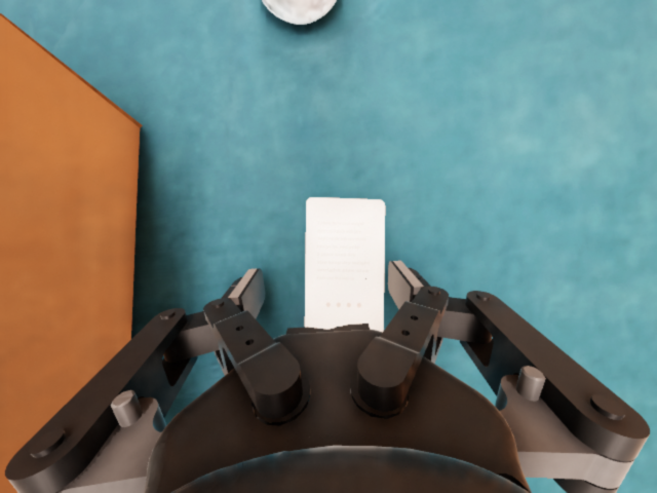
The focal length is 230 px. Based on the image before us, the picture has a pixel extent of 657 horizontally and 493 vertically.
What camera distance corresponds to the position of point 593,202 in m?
0.167

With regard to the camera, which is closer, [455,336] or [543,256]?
[455,336]

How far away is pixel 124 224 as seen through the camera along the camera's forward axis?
6.08 inches

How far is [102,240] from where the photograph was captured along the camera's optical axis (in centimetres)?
13.7

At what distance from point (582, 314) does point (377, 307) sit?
0.150 meters

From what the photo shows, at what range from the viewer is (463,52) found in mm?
169

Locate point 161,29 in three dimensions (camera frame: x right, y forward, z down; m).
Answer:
(-0.122, 0.168, -0.159)

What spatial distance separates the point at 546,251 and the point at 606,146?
8.9cm

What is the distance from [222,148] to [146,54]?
0.089 metres

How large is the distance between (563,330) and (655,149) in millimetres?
150

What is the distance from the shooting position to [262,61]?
0.168m

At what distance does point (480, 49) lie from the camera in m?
0.169

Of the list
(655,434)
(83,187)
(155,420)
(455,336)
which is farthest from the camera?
(655,434)

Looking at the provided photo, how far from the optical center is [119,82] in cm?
16.7

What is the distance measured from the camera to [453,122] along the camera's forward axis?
16.8 centimetres

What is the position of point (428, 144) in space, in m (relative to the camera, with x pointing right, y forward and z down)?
(0.073, 0.167, -0.075)

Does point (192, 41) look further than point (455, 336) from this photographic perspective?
Yes
